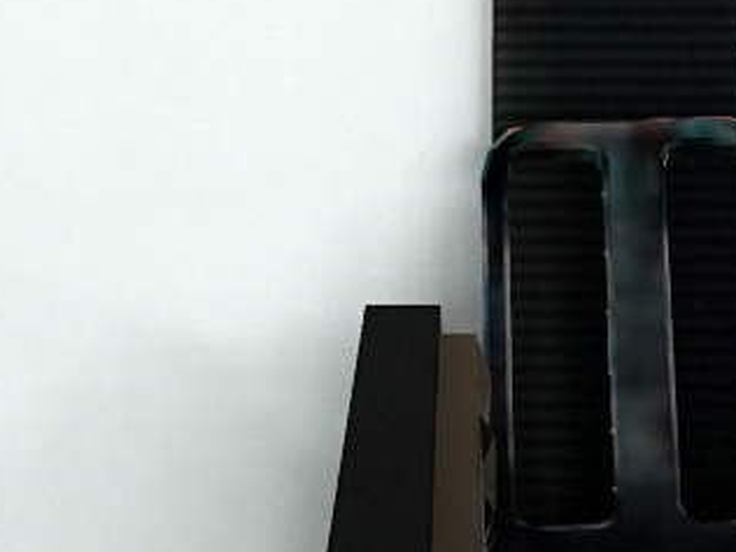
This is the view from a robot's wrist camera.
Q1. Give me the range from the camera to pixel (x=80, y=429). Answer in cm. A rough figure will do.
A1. 14 centimetres

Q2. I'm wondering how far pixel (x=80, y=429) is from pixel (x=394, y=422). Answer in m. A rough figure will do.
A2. 0.04 metres

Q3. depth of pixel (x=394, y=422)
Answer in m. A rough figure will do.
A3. 0.11 metres

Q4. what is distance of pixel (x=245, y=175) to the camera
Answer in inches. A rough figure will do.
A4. 5 inches

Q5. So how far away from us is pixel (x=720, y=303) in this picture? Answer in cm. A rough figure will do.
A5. 13 centimetres

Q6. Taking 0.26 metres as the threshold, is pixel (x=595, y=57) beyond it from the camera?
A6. no

